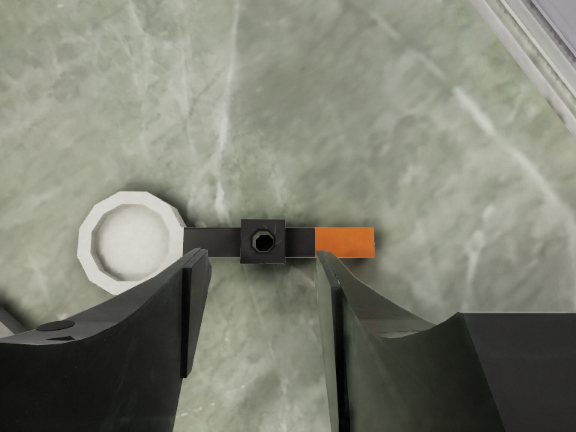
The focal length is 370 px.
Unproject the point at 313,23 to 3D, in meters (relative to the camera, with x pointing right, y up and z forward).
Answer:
(0.014, 0.105, 0.200)

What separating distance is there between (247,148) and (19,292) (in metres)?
0.132

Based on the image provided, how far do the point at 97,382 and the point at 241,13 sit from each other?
19.3 centimetres

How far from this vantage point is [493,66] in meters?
0.198

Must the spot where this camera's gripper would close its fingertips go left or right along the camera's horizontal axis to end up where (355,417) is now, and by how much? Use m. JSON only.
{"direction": "right", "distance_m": 0.026}

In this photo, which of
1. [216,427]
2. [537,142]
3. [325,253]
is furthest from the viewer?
[537,142]

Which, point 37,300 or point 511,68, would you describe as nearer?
point 37,300

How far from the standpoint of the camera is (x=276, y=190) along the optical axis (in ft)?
0.613

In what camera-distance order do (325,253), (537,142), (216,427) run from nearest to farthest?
(325,253)
(216,427)
(537,142)

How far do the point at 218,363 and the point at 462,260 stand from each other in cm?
13.1

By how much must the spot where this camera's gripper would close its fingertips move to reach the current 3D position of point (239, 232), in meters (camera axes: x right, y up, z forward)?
(-0.014, 0.004, 0.029)

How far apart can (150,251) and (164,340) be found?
0.077m

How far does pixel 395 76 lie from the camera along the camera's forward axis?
196mm

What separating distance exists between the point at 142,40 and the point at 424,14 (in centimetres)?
15.5

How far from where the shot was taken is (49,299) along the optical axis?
0.583 ft

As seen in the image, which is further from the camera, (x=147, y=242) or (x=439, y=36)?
(x=439, y=36)

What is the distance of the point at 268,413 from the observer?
0.173 m

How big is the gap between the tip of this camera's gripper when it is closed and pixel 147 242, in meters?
0.067

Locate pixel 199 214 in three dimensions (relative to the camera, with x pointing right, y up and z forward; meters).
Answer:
(-0.045, 0.001, 0.184)

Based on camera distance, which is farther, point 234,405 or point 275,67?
point 275,67

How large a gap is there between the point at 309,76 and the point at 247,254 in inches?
4.02

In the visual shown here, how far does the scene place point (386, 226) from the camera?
185 mm

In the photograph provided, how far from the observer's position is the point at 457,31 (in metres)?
0.201

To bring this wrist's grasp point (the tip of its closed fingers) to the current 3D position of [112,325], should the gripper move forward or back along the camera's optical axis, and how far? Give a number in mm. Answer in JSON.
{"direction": "back", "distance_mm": 67}

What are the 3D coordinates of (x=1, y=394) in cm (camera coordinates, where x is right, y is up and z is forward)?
(-3.6, -2.3, 4.6)

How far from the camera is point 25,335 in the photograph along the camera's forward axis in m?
0.067

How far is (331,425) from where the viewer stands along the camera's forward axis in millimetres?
116
